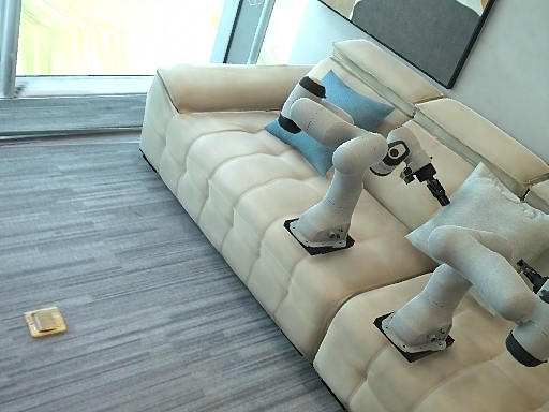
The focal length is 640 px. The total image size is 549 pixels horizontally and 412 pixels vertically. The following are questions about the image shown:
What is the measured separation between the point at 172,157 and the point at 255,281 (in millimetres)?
745

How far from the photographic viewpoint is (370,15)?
3166 millimetres

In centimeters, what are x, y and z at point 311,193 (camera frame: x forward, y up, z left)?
(259.2, 5.0, -14.9)

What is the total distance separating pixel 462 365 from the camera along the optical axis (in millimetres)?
2008

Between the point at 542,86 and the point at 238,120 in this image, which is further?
the point at 238,120

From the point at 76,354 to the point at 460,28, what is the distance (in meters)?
2.033

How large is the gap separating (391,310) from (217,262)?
2.790ft

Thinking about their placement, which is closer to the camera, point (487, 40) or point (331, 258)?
point (331, 258)

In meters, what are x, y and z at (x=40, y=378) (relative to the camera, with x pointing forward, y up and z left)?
(1.997, -0.535, 0.728)

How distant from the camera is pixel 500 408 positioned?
1.906m

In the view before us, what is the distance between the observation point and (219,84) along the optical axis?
2.957m

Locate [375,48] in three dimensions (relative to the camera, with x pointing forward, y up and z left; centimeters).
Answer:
(307.1, 75.1, -48.4)

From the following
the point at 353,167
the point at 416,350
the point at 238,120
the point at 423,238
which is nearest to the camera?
the point at 416,350

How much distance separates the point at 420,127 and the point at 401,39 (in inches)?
20.45

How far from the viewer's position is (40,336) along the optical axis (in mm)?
2125

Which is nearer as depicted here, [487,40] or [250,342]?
[250,342]

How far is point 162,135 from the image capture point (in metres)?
2.924

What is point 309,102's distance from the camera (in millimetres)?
2204

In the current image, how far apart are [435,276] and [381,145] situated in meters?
0.492

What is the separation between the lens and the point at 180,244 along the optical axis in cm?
272.9

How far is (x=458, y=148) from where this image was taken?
264.1 centimetres

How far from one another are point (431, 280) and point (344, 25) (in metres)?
1.830

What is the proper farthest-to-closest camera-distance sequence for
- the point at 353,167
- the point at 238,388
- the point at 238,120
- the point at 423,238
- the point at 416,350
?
the point at 238,120 → the point at 423,238 → the point at 238,388 → the point at 353,167 → the point at 416,350
